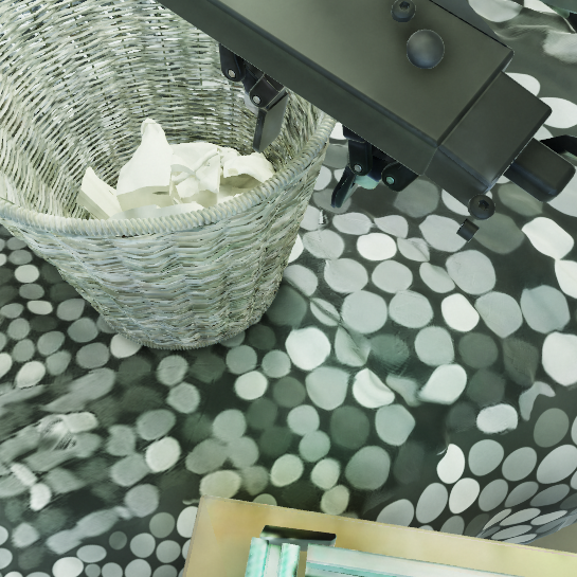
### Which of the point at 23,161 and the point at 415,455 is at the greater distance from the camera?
the point at 415,455

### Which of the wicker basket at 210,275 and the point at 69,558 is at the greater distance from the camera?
the point at 69,558

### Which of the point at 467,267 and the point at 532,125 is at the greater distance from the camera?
the point at 467,267

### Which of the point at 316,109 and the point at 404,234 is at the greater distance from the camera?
the point at 404,234

